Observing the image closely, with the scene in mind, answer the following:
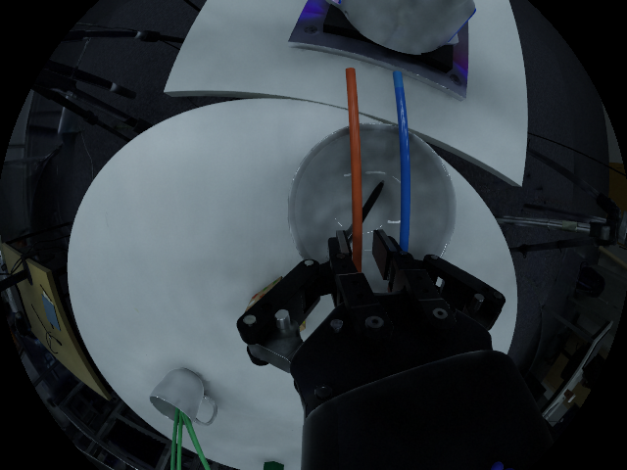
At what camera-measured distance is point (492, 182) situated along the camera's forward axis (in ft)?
3.087

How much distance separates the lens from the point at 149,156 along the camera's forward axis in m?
0.238

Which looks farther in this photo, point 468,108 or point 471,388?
point 468,108

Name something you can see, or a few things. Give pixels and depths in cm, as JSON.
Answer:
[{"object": "pen", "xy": [375, 195], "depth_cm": 22.0}, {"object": "blue straw", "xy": [404, 207], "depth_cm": 16.4}, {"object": "orange straw", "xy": [350, 80], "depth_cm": 14.1}, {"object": "mug", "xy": [172, 395], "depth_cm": 24.2}]

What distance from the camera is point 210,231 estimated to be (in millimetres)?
263

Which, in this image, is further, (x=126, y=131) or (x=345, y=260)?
(x=126, y=131)

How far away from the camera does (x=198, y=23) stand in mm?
191

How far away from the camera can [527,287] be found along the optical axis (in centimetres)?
110.3

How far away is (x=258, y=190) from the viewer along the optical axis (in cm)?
25.1

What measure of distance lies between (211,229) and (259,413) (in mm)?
404

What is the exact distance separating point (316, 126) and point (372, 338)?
0.765 ft

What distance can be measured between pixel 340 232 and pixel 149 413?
0.858 m

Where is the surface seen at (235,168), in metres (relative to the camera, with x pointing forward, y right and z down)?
(0.245, -0.094, -0.080)

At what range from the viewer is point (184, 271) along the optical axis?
276 millimetres

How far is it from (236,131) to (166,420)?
828 mm

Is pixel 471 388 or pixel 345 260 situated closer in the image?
pixel 471 388

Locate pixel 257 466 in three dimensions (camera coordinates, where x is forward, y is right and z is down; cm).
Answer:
(46.3, -20.8, 85.7)

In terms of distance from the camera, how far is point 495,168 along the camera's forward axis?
241 mm
